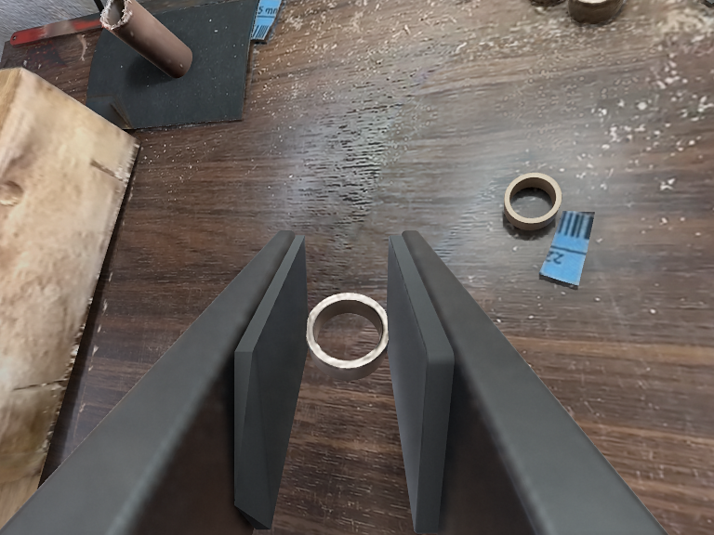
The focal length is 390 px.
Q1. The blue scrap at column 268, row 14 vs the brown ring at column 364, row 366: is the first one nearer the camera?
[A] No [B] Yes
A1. A

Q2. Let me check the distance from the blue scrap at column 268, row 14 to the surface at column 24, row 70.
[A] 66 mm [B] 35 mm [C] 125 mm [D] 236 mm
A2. C

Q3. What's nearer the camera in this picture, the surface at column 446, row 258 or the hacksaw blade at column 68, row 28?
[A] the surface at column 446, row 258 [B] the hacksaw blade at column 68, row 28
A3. A

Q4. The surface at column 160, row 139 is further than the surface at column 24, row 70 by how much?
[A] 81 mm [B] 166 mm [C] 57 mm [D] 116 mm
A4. C

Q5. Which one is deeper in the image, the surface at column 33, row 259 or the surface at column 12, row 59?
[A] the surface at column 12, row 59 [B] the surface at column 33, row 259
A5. A

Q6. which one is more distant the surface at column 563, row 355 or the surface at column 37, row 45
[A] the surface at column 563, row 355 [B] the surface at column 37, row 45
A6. B

